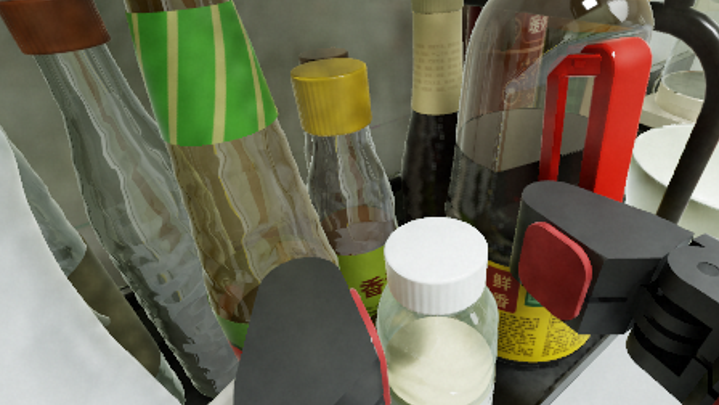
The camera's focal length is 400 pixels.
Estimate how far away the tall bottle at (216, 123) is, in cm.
12.8
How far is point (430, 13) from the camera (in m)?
0.21
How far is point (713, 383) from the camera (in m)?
0.11
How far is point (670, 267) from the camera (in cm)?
11.7
